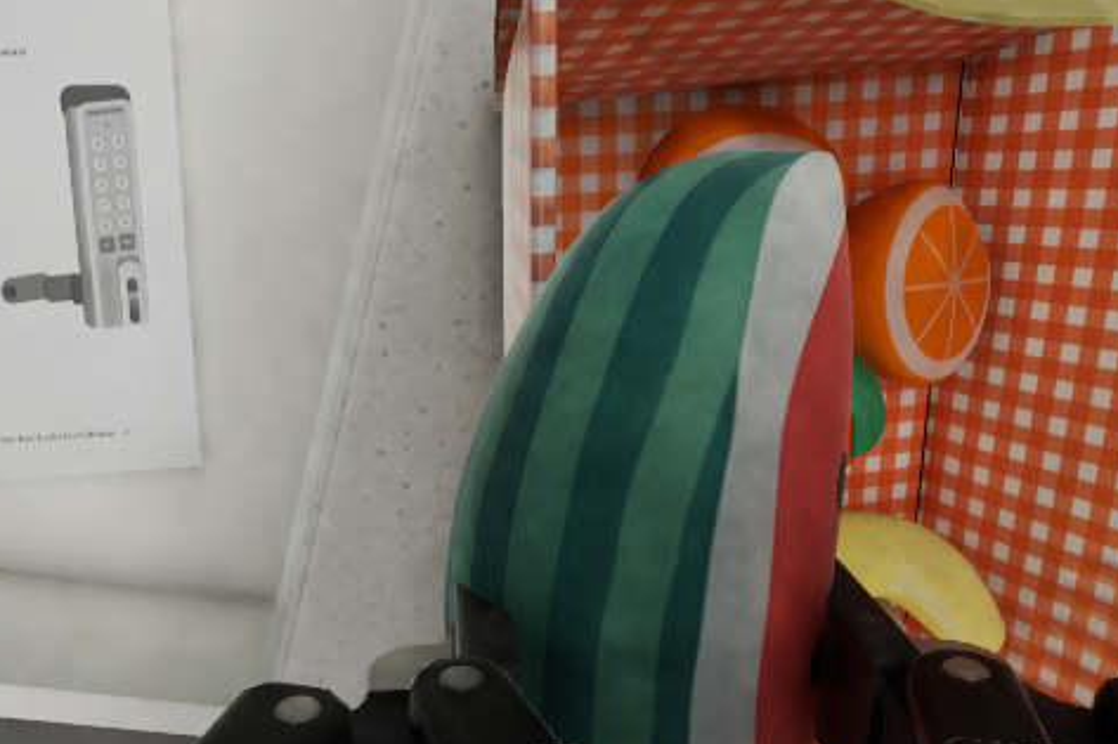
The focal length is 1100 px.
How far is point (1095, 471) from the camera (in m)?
0.295
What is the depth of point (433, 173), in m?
0.301
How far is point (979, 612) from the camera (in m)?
0.302
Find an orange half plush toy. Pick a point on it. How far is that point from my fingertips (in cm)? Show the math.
Where the fingertips would meet: at (634, 600), depth ≈ 17.3 cm
Orange half plush toy: at (932, 244), depth ≈ 29.0 cm
Ahead = object depth - fingertip depth = 29.0 - 17.3 = 11.7 cm
Right of the fingertips ≈ 10.0 cm
Down from the fingertips ≈ -7.2 cm
Total distance = sqrt(ahead^2 + right^2 + down^2) = sqrt(11.7^2 + 10.0^2 + (-7.2)^2) = 17.0 cm
